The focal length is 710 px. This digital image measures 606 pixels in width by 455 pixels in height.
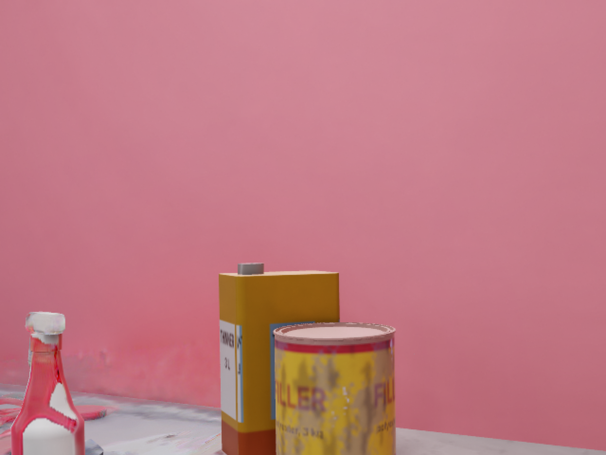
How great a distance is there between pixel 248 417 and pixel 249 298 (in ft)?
0.557

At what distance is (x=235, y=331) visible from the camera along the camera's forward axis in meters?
1.019

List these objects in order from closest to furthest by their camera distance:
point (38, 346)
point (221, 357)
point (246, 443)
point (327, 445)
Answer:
1. point (38, 346)
2. point (327, 445)
3. point (246, 443)
4. point (221, 357)

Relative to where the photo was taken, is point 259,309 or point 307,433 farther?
point 259,309

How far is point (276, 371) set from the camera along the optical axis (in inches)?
37.05

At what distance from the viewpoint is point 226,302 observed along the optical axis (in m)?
1.054

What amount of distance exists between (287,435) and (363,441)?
3.87 inches

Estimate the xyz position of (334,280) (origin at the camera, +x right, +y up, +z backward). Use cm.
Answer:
(4.8, -7.9, -106.9)

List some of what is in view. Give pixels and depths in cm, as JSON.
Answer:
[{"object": "red bottle", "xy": [53, 426], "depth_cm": 79.3}]

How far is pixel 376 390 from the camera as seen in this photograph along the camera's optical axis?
35.78 inches

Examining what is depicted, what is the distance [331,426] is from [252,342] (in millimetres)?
186

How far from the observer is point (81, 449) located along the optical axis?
0.820m

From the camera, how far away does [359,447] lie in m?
0.894

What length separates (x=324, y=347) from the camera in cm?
89.0

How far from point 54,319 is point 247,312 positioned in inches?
11.43

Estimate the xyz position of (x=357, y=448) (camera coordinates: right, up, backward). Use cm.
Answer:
(6.9, -27.9, -89.3)

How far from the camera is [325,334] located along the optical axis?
958 mm

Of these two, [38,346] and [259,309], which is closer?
[38,346]
